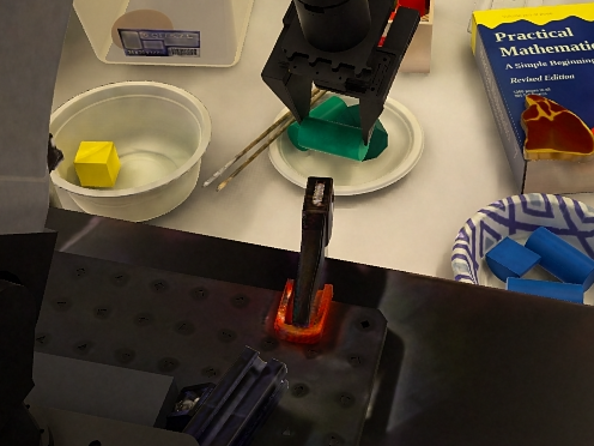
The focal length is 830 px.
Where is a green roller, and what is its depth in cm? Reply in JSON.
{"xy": [339, 144], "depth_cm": 74.2}
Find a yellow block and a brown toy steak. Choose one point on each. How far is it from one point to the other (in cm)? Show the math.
Yellow block: at (99, 161), depth ~ 74.6 cm
Brown toy steak: at (567, 128), depth ~ 75.6 cm
Gap across the image ~ 42.3 cm
Depth gap = 75.6 - 74.6 = 1.0 cm
Total distance = sqrt(gap across the image**2 + depth gap**2) = sqrt(42.3**2 + 1.0**2) = 42.3 cm
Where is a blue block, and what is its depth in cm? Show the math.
Position in the image: (558, 257)
Edge pixels: (528, 237), (593, 281)
Span in pixels = sqrt((593 - 528)**2 + (281 - 237)**2) = 78 px
True span ~ 6.5 cm
Depth = focal length * true span / span in pixels = 830 * 6.5 / 78 = 69.2 cm
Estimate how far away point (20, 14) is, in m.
0.303
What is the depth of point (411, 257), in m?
0.722
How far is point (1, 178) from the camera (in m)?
0.308
